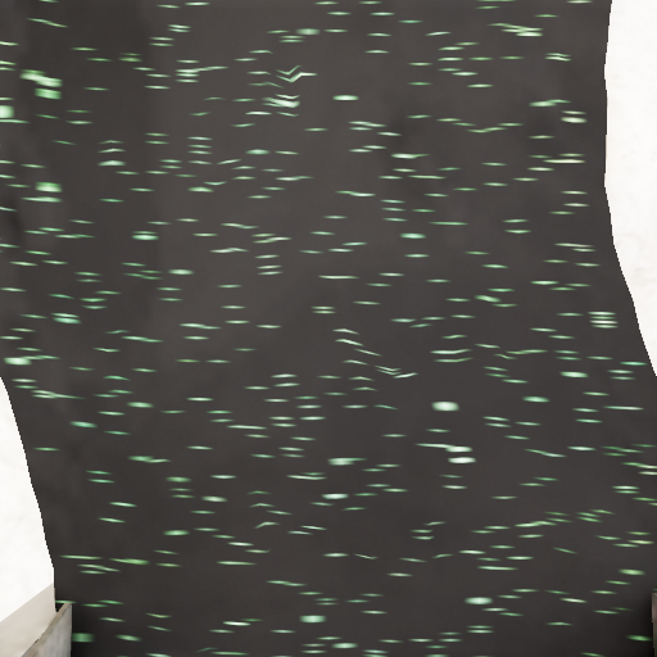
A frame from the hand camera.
| point (460, 289) depth value | 2.9 inches |
| camera range to point (99, 542) | 2.8 inches |
| depth at point (330, 402) | 2.9 inches |
| point (94, 9) distance from viewpoint | 3.0 inches |
